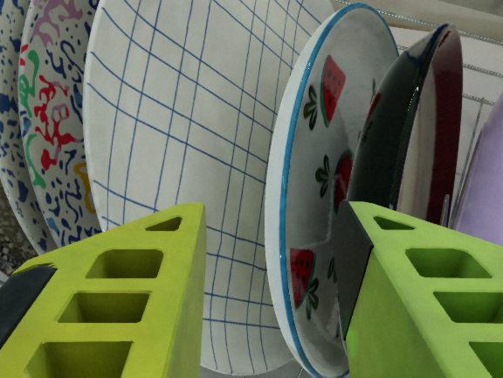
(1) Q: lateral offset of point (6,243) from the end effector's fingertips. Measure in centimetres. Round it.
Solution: 11 centimetres to the left
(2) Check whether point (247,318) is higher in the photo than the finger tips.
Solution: no
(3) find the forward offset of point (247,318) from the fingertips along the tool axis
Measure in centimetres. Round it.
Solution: 8 centimetres
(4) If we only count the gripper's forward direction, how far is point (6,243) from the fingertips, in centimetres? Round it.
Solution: 8 centimetres
